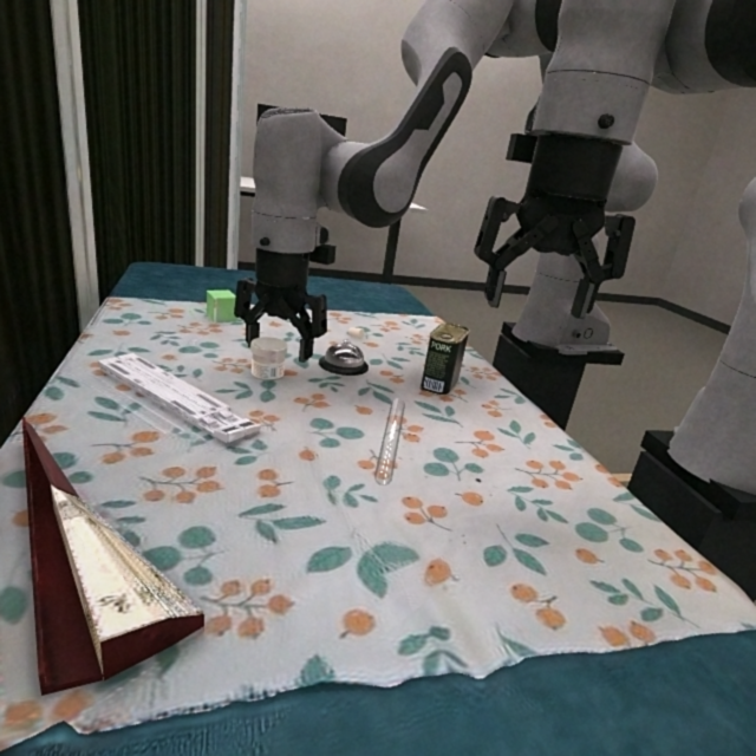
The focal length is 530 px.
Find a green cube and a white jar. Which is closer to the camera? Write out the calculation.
Green cube: at (219, 301), depth ≈ 99.1 cm
White jar: at (277, 365), depth ≈ 79.4 cm
Compare the depths: 79.4 < 99.1
Closer to the camera: white jar
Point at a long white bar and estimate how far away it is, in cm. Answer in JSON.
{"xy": [144, 375], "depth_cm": 72.7}
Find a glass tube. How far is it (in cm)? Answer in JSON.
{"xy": [390, 442], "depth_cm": 64.2}
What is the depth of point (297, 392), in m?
0.774
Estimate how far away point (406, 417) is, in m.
0.753
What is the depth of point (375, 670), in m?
0.379
